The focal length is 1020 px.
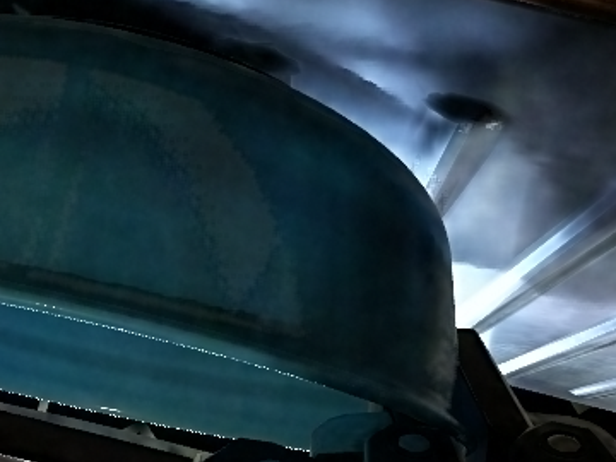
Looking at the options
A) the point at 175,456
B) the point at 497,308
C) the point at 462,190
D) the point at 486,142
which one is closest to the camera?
the point at 486,142

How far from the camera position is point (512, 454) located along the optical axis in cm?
12.6

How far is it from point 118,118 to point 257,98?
17 millimetres

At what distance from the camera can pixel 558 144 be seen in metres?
0.14

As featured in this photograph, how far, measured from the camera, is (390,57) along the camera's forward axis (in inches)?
4.92

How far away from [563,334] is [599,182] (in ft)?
0.41

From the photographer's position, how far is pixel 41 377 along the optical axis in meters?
0.20

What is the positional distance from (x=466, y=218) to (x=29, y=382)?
0.09 meters

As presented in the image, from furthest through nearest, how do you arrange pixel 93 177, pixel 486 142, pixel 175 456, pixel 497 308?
1. pixel 175 456
2. pixel 497 308
3. pixel 486 142
4. pixel 93 177

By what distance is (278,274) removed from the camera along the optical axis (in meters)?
0.11

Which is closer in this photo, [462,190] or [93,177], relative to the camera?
[93,177]

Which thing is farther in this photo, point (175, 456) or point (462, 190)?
point (175, 456)

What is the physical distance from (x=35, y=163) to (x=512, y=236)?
4.22 inches

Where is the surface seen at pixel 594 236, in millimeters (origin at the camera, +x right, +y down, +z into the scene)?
(47, 1, 172)

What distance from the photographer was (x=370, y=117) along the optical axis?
0.481 ft

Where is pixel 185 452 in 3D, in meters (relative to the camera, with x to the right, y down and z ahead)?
(-0.062, 0.113, 0.512)

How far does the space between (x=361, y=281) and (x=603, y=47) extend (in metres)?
0.04

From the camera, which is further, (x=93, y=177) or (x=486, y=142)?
(x=486, y=142)

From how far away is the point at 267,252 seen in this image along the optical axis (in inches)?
4.26

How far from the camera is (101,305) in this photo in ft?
0.32

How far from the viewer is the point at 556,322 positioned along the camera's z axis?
253 millimetres

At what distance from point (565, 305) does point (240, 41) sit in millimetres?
128

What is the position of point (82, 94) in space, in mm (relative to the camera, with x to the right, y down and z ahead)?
(-24, -14, 109)
